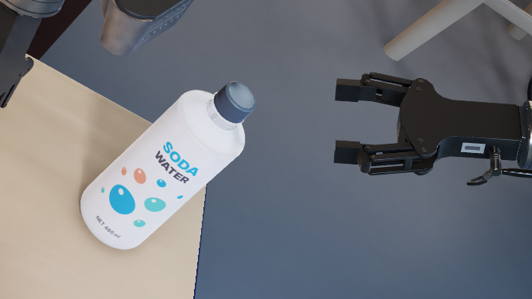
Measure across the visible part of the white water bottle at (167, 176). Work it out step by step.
Real span ≈ 6.6 cm
Edge pixels: (134, 141), (189, 198)
Span in the image = sqrt((189 - 134)^2 + (198 - 141)^2) = 79 px
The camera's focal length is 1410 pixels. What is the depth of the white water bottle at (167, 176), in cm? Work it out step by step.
Distance = focal length * real span / span in the image = 1410 * 6.6 / 79 = 117.8 cm
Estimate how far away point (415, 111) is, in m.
1.139
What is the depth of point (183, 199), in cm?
117.9
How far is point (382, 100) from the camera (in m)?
1.172
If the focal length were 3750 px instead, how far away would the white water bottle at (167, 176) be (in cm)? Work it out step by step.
Distance = focal length * real span / span in the image = 3750 * 6.6 / 79 = 313.3 cm
